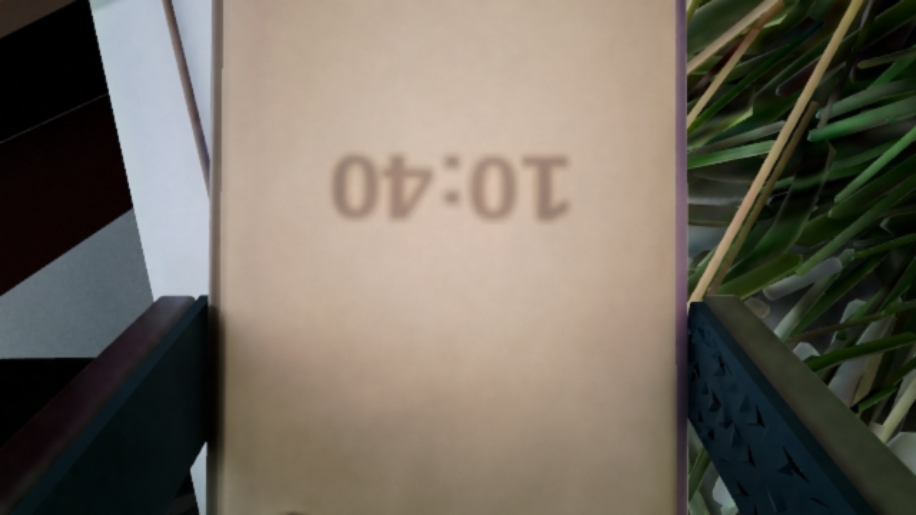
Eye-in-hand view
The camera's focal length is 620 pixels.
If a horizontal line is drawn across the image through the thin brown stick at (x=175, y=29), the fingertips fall below it.
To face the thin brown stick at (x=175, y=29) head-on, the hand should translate 10 centimeters left and 4 centimeters up.
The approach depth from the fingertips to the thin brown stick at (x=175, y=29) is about 14 centimeters.
